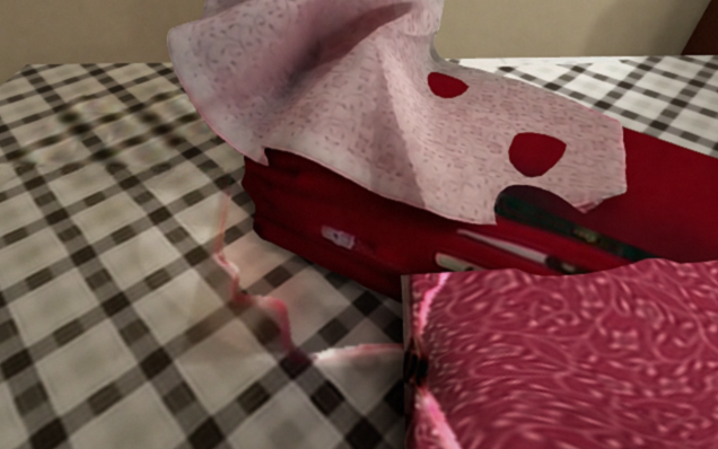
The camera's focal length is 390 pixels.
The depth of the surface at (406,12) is 8.1 in.
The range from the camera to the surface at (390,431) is 5.6 in.
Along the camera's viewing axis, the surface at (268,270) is 7.9 in out.
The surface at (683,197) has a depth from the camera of 6.2 in.
